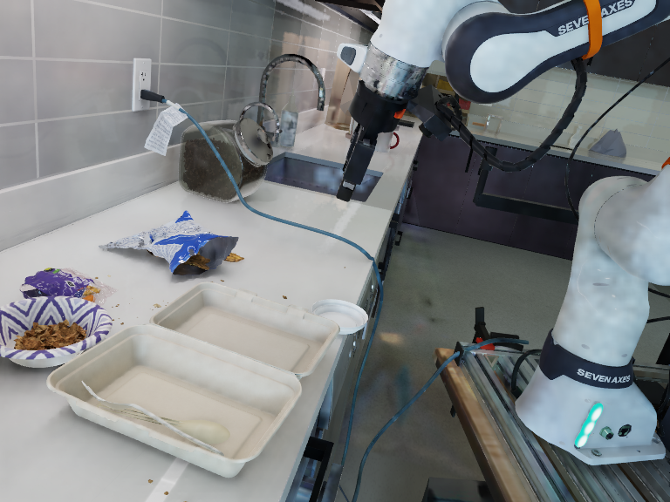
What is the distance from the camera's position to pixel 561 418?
75.8 cm

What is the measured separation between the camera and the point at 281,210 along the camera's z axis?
1.354 metres

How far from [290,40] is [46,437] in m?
1.999

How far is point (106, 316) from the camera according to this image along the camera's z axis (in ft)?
2.178

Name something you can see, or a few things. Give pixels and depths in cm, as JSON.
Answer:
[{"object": "snacks", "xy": [69, 335], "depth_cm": 64.5}, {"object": "blue silver snack bag", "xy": [167, 240], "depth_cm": 92.1}, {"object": "blue power cable", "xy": [159, 128], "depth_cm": 117.9}, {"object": "beige takeaway container", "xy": [227, 342], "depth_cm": 69.9}]

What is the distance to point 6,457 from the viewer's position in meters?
0.484

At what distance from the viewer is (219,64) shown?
1554 millimetres

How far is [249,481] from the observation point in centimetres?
50.8

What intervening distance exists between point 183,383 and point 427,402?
5.510ft

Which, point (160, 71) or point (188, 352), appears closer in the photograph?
point (188, 352)

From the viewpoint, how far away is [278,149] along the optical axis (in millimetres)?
2130

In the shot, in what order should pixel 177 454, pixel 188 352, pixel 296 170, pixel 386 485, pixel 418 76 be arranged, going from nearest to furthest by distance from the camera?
pixel 177 454
pixel 188 352
pixel 418 76
pixel 386 485
pixel 296 170

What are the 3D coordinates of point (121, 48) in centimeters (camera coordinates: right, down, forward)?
(-44.6, -42.4, 107.8)

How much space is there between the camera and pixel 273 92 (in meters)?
2.124

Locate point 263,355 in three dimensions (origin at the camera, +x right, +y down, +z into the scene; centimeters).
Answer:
(-9.4, 13.8, 68.5)

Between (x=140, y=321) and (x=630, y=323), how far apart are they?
0.683m

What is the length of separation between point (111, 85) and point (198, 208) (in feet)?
1.078

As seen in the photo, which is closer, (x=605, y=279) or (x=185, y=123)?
(x=605, y=279)
